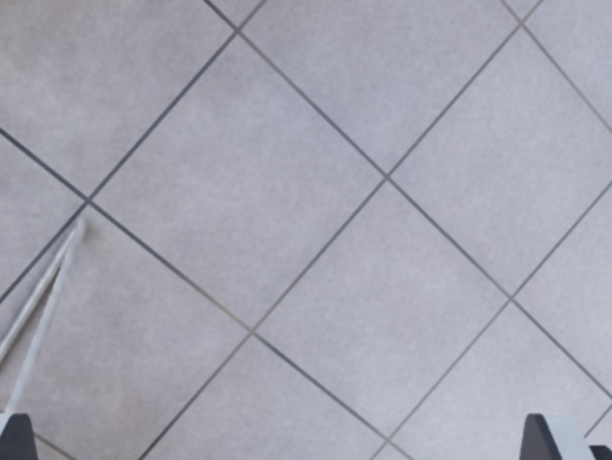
Could you estimate how far the point at (396, 326) is from the camera? Use a full sentence.
Answer: The distance from the camera to the point at (396, 326) comes out to 121.4 centimeters.
Is distance camera to the point at (126, 101) smaller than 70 centimeters? (yes/no)
Answer: No
I'd like the distance from the camera to the point at (134, 174). Tell me briefly.
Answer: The depth of the point at (134, 174) is 105.3 centimeters.
How far into the scene is the point at (257, 346), counting from the camera? Use a full sentence.
Answer: The distance from the camera to the point at (257, 346) is 115.6 centimeters.
How far does the point at (321, 170) sit from the point at (537, 139)? Use a full sentence.
Answer: The real-world distance between the point at (537, 139) and the point at (321, 170) is approximately 34.8 centimeters.
In this picture, how far from the camera is the point at (321, 170)? Use a full sentence.
Answer: The z-distance from the camera to the point at (321, 170) is 112.6 centimeters.
